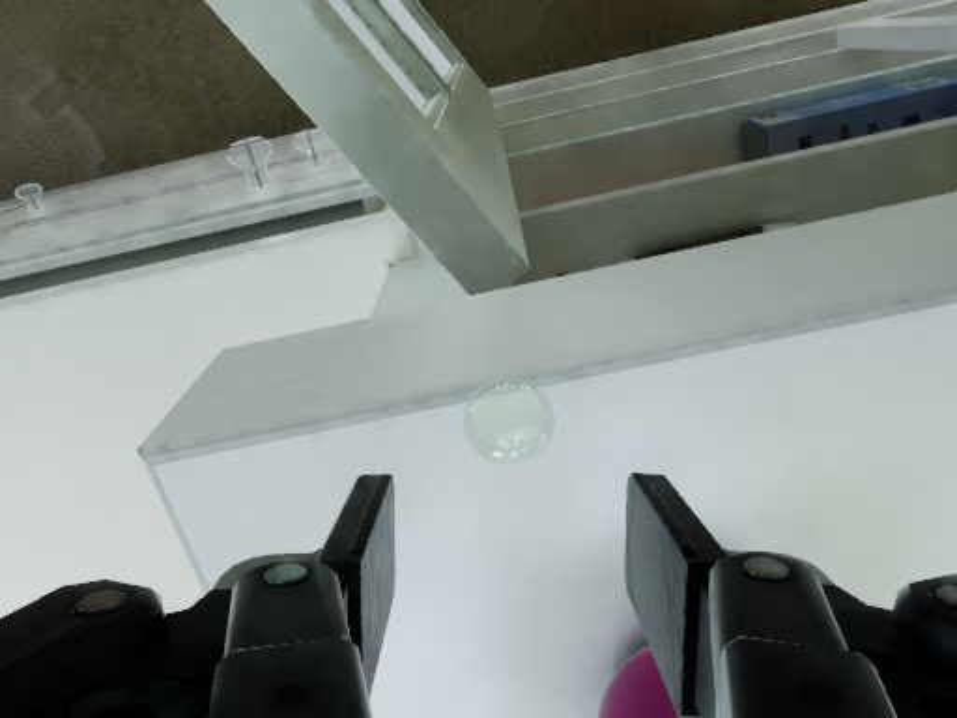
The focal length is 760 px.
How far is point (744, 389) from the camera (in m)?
0.159
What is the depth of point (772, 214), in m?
0.534
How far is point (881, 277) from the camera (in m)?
0.162
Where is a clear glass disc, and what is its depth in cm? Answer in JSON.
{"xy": [516, 429], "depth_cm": 15.3}
